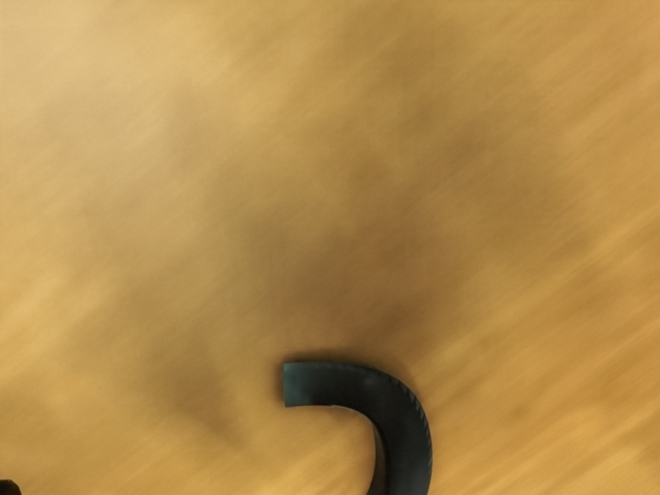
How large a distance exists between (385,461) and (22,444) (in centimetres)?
10.2

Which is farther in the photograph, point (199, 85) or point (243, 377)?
point (243, 377)

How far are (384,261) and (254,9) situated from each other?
73mm

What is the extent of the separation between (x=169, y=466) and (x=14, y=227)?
0.082 metres

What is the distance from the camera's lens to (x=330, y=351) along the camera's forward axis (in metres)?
0.182

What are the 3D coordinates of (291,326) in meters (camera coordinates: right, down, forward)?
(-0.011, 0.022, 0.176)

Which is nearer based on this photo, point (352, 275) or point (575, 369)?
point (352, 275)

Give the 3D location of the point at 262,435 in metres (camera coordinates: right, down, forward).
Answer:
(-0.020, 0.056, 0.188)

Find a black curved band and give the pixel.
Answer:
(394, 452)

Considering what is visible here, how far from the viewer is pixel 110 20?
0.456ft

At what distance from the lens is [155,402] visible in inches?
6.94

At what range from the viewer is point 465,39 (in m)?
0.157

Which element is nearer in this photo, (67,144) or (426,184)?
(67,144)

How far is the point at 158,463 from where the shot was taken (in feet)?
0.604

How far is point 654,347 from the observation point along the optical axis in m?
0.207

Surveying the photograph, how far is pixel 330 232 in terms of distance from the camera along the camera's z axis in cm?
16.8

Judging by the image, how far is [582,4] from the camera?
0.523 feet

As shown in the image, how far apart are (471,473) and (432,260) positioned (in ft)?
0.267
